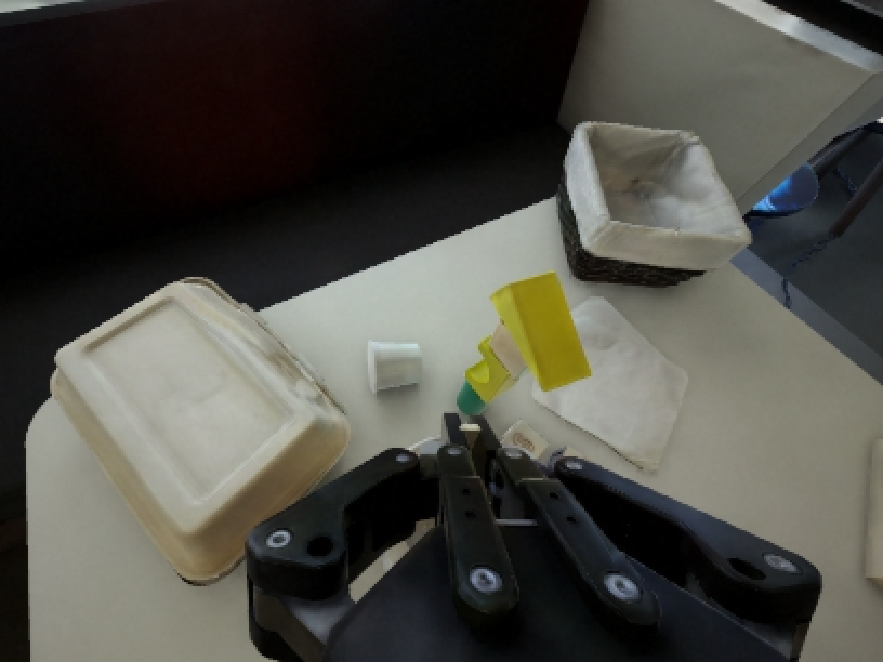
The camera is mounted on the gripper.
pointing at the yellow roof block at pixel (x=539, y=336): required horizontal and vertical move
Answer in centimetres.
Move the gripper 4 centimeters to the right and 4 centimeters up.
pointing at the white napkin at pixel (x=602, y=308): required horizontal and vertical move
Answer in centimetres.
Move the gripper 19 centimeters to the right and 4 centimeters up.
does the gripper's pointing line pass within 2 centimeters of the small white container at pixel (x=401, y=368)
No
